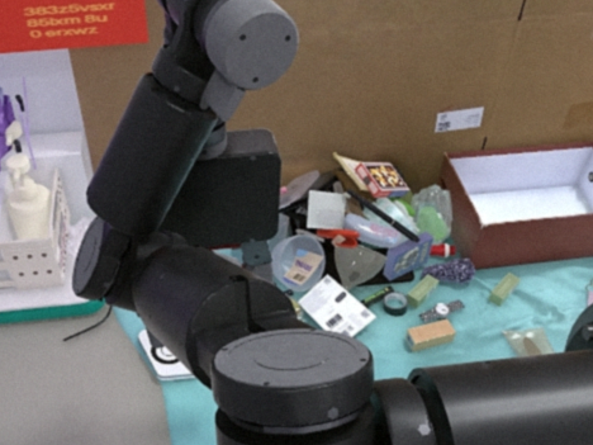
### Give the depth of the dark red open box near 522,212 relative to the camera. (in inches)
51.1 in.

### Range to the white printed card near 328,312 in inches?
42.9 in.

### For this image, is point 41,236 less than 30 in away from the camera? Yes or no?
No.

### Depth reading at point 240,218 in inches?
28.2 in.

### distance camera point 508,213
(in inches)
50.9 in.

### Looking at this photo, what's the depth of point 517,176 in inches?
51.8 in.

### Work out how far point 219,199 is from the camera's viewpoint. (in inches)
27.3 in.

